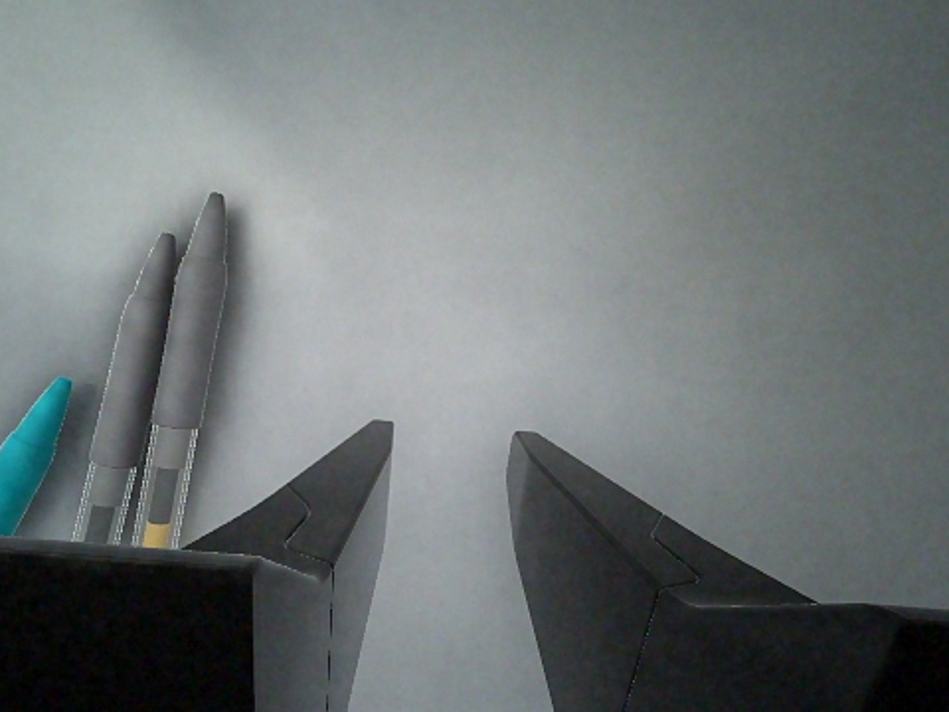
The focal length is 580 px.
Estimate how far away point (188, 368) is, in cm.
13.9
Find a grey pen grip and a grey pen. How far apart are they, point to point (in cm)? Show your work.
Grey pen grip: pixel (113, 444), depth: about 13.8 cm
Grey pen: pixel (157, 485), depth: about 13.8 cm
Difference in the image plane: about 1.4 cm
Depth difference = 13.8 - 13.8 = 0.0 cm
Straight-line distance = sqrt(difference in the image plane^2 + depth difference^2) = sqrt(1.4^2 + 0.0^2) = 1.4 cm
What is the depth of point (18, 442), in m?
0.140
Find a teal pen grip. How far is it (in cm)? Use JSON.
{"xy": [26, 463], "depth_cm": 14.0}
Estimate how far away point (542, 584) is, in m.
0.085
